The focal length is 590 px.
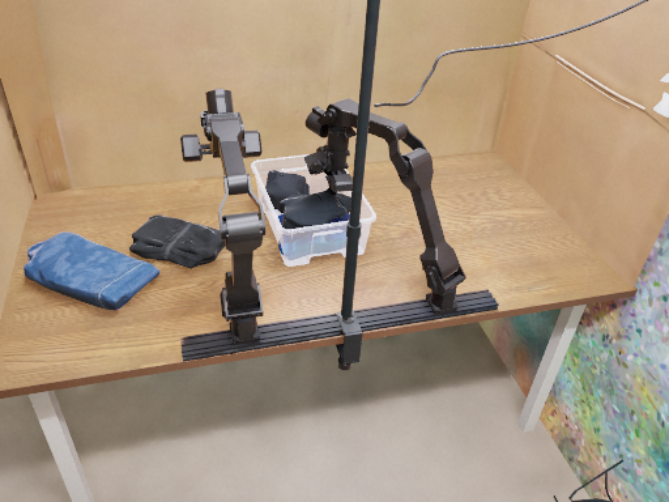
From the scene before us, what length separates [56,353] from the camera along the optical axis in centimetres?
135.2

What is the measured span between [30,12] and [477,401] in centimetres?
192.7

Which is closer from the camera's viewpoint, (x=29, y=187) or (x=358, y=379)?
(x=29, y=187)

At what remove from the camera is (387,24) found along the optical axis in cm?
183.4

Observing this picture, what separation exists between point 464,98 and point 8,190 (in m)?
1.46

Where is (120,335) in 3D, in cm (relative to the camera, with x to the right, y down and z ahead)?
(-50.5, 19.9, 140.7)

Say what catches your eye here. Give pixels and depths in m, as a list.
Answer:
- blue folded jeans [99,276]: 1.497 m
- black folded cloth [167,239]: 1.648 m

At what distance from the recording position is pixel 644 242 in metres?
1.57

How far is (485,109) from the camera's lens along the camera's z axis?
212.5 cm

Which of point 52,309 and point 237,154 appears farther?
point 52,309

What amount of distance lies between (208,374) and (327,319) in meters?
1.01

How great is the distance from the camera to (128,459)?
1.99 meters

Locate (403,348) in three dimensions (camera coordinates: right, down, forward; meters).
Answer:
(0.283, 0.402, 2.454)

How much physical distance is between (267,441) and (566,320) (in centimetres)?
107.6

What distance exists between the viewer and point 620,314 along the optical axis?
1720 mm

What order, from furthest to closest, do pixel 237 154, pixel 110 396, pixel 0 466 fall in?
pixel 110 396, pixel 0 466, pixel 237 154

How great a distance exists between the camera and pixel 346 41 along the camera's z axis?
1831 millimetres

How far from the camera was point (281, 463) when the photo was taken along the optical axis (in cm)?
200.8
